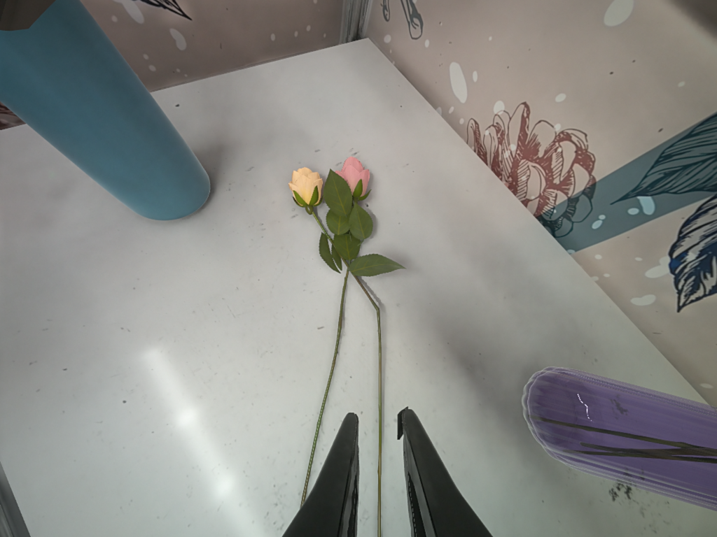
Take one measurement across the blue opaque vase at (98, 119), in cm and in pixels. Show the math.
Actual span: about 8.5 cm
Edges: (58, 150), (144, 86)
Span in the image = sqrt((144 - 58)^2 + (150 - 86)^2) = 107 px
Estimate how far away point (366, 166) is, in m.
0.371
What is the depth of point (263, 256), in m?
0.294
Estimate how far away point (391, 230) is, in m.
0.342
